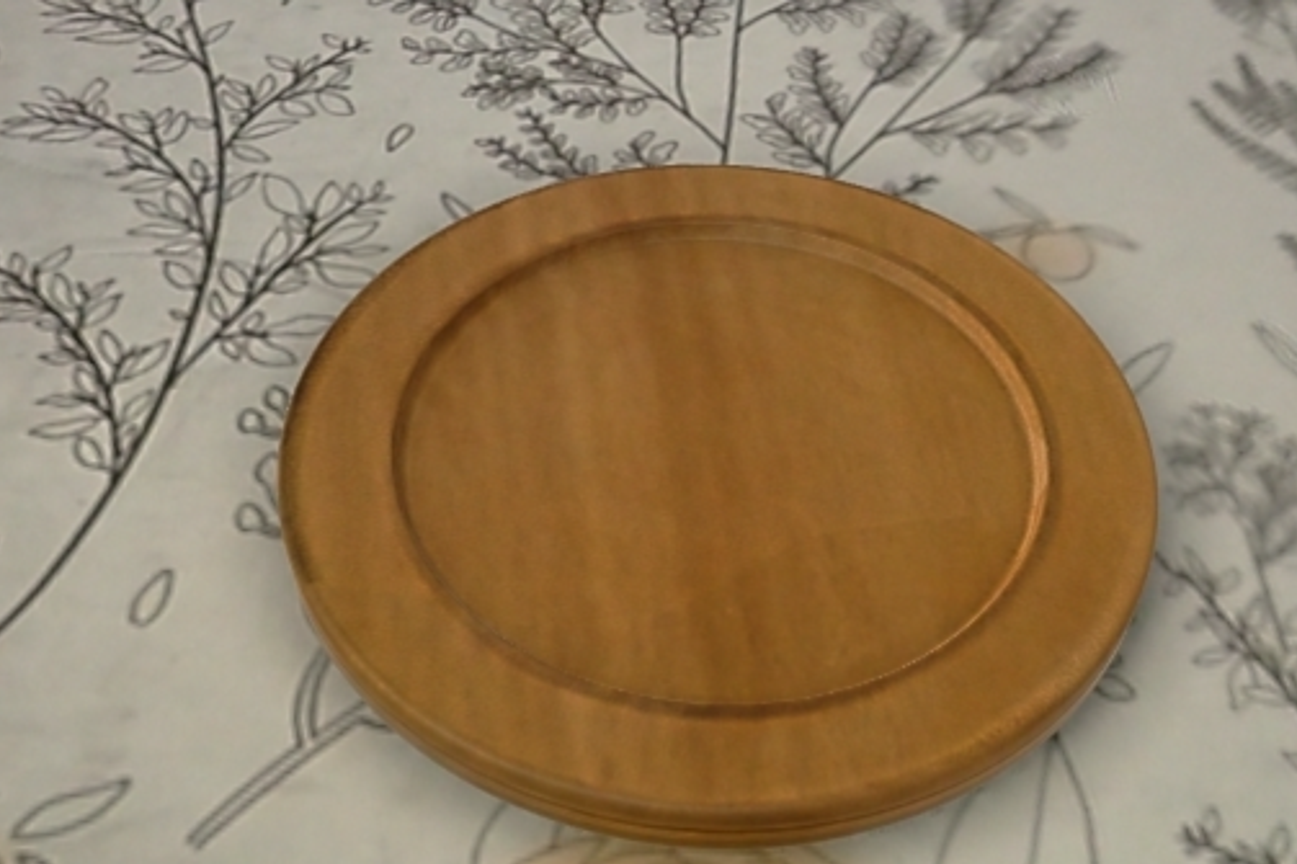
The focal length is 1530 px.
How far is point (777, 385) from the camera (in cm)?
16.7
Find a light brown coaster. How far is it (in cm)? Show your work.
Pixel: (782, 403)
Opposite edges: (278, 506), (1157, 506)
Span in the image = 1157 - 278 = 879 px
Real span ≈ 8.8 cm
Distance from the camera = focal length · real span / span in the image = 1530 · 8.8 / 879 = 15.3 cm
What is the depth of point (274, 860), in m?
0.137
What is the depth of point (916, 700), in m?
0.141
